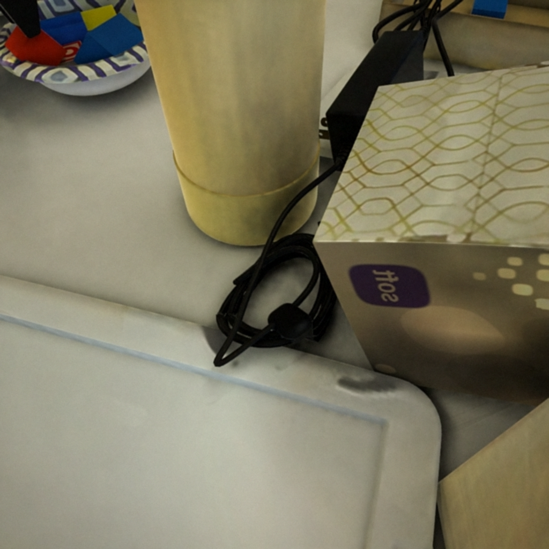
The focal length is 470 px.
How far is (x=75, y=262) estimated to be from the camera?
31.2 centimetres

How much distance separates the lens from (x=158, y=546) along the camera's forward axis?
8.31 inches

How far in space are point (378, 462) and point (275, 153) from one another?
165 mm

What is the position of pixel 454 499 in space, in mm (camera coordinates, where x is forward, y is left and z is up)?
(201, -76, -96)

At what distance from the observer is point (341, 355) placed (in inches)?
10.61

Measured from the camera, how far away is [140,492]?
0.224 m

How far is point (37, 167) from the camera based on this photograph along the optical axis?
364mm

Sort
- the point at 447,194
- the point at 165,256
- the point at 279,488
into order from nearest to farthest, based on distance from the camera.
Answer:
1. the point at 447,194
2. the point at 279,488
3. the point at 165,256

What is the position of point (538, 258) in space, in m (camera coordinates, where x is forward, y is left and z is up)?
(0.147, -0.082, 0.005)

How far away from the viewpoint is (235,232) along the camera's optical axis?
0.988 feet

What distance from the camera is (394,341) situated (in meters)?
0.218

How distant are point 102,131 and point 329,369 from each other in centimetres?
27.4

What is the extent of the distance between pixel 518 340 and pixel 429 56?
33.1 cm

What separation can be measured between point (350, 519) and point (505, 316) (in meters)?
0.115

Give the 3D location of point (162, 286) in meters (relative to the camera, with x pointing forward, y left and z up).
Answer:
(0.299, 0.071, -0.008)

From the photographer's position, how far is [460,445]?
240 millimetres

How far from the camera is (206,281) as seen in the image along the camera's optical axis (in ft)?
0.986

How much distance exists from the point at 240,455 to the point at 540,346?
142 millimetres

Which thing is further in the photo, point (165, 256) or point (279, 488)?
point (165, 256)

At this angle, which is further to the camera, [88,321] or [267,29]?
[88,321]

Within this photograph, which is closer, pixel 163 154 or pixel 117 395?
pixel 117 395

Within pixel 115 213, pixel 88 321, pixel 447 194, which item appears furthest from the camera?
pixel 115 213

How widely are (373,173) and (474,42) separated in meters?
0.288
